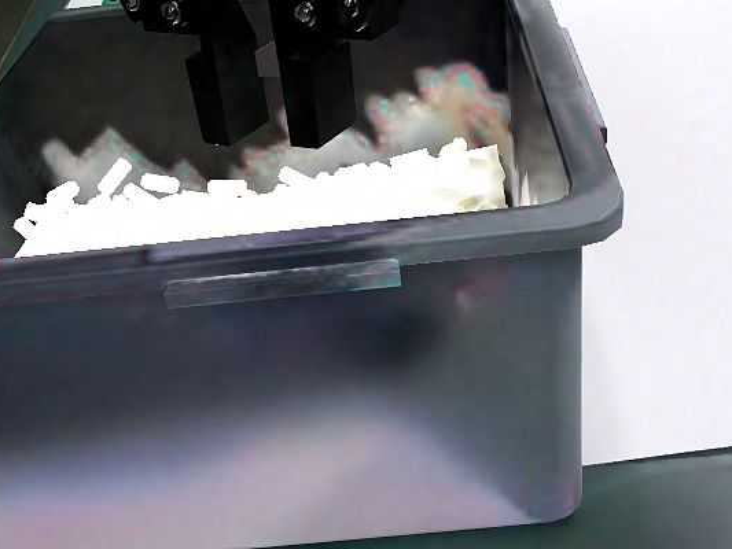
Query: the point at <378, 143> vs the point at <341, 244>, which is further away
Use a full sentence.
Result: Of the pair the point at <378, 143> and the point at <341, 244>, the one farther out is the point at <378, 143>.
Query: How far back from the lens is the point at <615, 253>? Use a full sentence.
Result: The point at <615, 253> lies at roughly 33.6 centimetres from the camera.
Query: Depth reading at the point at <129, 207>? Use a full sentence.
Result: The depth of the point at <129, 207> is 32.3 centimetres.
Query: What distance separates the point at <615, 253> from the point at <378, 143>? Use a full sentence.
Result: In the real scene, the point at <615, 253> and the point at <378, 143> are separated by 7.1 centimetres, point to point.
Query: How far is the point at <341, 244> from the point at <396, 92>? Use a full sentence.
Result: The real-world distance between the point at <341, 244> and the point at <396, 92> is approximately 12.7 centimetres.
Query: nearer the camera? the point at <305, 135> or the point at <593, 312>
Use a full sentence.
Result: Checking the point at <305, 135> against the point at <593, 312>, the one with less depth is the point at <305, 135>.
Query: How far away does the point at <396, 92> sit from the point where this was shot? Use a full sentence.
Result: The camera sees the point at <396, 92> at a depth of 32.6 centimetres.
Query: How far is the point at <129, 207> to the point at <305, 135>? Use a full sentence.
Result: distance from the point at <129, 207> to the point at <305, 135> is roughly 8.9 centimetres
